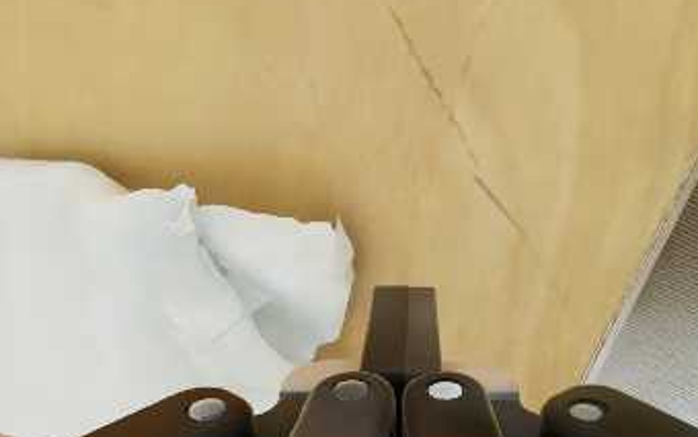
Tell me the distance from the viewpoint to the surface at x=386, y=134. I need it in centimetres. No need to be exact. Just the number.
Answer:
26
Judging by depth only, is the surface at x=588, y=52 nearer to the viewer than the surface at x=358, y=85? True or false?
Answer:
true
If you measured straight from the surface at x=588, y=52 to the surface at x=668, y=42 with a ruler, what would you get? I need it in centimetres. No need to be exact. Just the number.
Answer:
2
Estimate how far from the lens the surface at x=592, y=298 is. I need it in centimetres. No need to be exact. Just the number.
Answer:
25
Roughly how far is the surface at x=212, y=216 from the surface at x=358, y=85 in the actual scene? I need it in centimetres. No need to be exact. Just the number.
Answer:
6
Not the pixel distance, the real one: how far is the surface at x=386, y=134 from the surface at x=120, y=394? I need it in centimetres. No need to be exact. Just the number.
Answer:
14
